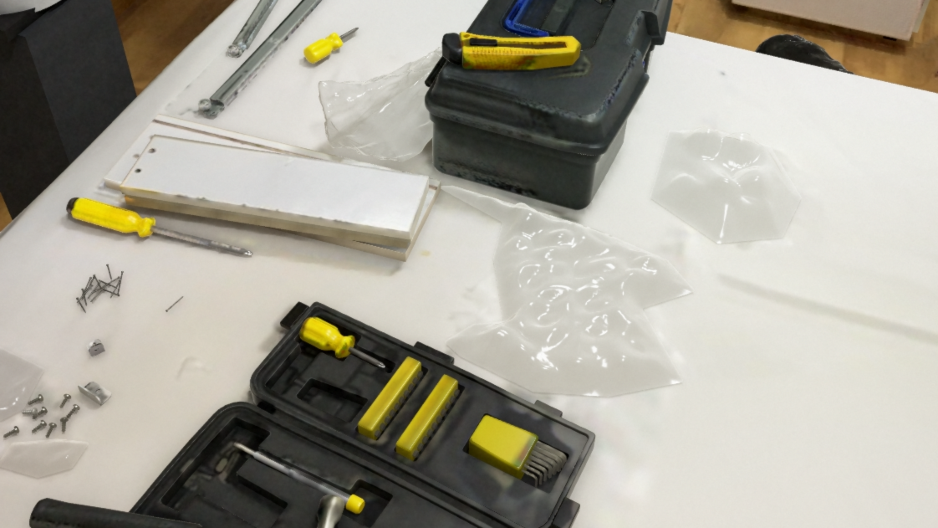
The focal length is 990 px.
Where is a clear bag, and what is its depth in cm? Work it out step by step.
Location: (739, 167)
Edge pixels: (662, 154), (792, 216)
Size in pixels = sqrt((792 - 662)^2 + (216 - 154)^2) = 144 px
Real size: about 16.4 cm
Distance = focal length * real size / size in pixels = 990 * 16.4 / 144 = 112.7 cm
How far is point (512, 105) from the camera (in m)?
1.016
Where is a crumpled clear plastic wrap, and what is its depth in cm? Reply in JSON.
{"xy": [601, 333], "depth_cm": 94.5}
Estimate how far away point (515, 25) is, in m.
1.109
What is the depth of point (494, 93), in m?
1.019
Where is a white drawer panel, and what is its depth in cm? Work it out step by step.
Location: (209, 182)
Edge pixels: (135, 162), (420, 208)
Size in pixels = sqrt((420 - 135)^2 + (208 - 162)^2) = 289 px
Real size: about 30.4 cm
Distance = focal length * real size / size in pixels = 990 * 30.4 / 289 = 104.1 cm
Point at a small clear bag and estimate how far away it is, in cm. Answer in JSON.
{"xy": [53, 458], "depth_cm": 82.5}
